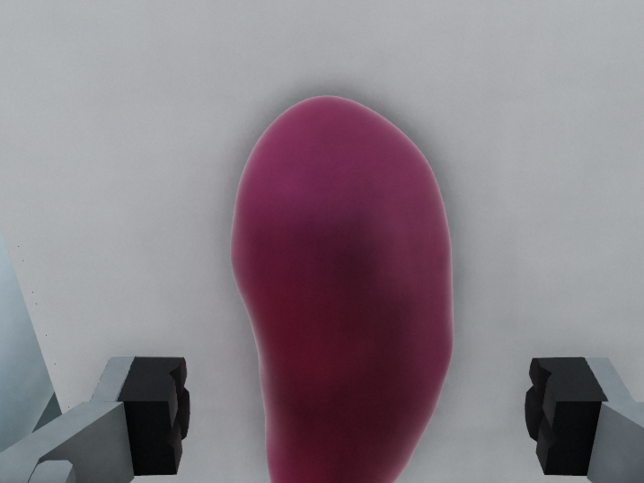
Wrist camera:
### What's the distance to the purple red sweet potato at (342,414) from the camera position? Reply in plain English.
15.2 centimetres or so.

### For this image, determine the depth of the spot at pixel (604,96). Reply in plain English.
The spot at pixel (604,96) sits about 16.4 centimetres away.

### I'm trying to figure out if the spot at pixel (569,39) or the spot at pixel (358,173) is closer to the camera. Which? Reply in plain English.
The spot at pixel (358,173) is the nearer one.

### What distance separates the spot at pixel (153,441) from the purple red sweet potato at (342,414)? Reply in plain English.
Straight line: 3.8 centimetres.

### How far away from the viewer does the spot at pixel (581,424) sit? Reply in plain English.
About 13.8 centimetres from the camera.

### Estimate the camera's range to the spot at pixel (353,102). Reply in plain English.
Approximately 14.5 centimetres.

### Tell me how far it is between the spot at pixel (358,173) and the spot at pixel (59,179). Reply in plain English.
Roughly 7.8 centimetres.

